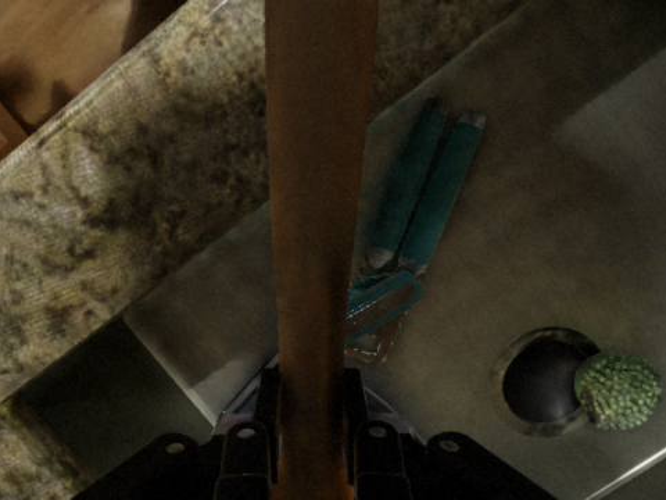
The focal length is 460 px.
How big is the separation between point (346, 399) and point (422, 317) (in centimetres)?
25.5

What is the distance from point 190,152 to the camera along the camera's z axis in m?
0.210

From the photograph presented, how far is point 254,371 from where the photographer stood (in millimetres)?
395

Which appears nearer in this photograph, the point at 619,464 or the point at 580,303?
the point at 580,303

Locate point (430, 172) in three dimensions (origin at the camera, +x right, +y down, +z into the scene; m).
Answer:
(0.077, -0.061, 0.370)

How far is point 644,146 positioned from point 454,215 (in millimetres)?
156

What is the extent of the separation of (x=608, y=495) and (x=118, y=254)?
458mm

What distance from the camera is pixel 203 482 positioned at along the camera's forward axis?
11.7cm

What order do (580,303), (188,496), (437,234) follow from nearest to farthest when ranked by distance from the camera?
(188,496) → (437,234) → (580,303)

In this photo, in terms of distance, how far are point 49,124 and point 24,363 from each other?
0.394ft

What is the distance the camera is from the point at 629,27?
1.171 feet

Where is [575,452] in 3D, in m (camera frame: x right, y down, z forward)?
(0.216, 0.181, 0.423)

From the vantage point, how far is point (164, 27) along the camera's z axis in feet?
0.667

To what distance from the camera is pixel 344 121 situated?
0.144 meters

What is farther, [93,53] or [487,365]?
[93,53]

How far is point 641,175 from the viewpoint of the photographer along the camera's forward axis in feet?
1.243

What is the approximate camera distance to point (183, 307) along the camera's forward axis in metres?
0.382
